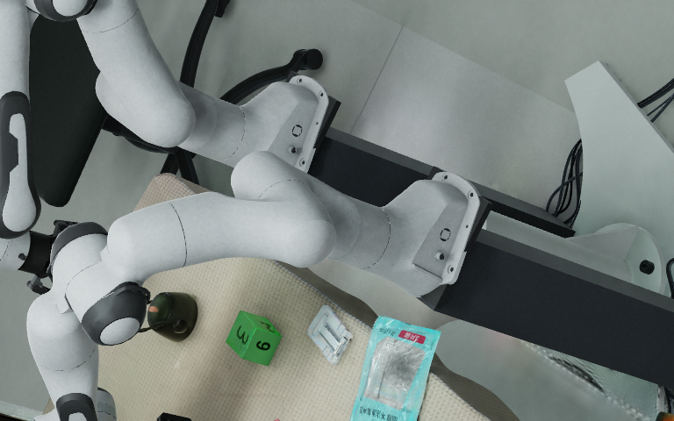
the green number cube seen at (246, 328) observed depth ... 14ft
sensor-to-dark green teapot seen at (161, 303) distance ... 15ft
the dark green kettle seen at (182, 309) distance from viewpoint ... 15ft
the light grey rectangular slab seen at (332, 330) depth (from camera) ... 14ft
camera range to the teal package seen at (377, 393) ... 13ft
